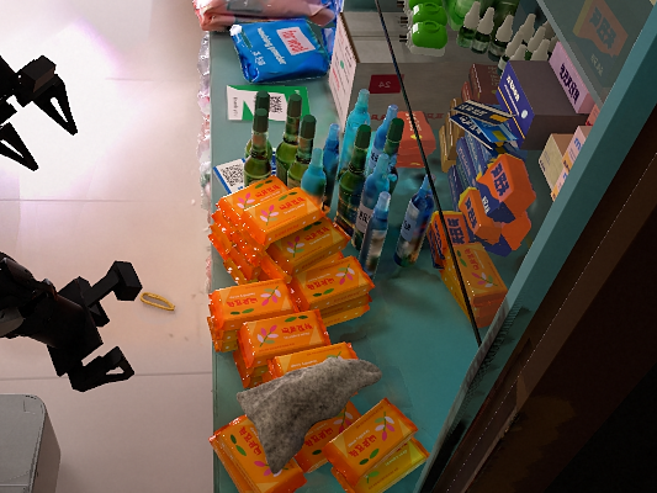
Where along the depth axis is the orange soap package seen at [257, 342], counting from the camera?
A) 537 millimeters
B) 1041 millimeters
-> B
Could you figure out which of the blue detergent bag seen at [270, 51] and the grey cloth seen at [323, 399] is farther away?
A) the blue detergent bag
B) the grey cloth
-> A
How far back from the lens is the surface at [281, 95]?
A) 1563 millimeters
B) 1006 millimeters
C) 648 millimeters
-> A
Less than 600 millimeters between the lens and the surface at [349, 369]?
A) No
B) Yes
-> A
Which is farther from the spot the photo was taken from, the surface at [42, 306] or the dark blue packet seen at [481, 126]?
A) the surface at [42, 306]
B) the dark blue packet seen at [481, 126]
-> B
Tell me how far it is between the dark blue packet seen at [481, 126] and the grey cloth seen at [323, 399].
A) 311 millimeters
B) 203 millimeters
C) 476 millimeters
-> C
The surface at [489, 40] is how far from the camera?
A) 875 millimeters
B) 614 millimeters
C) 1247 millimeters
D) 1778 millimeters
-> C
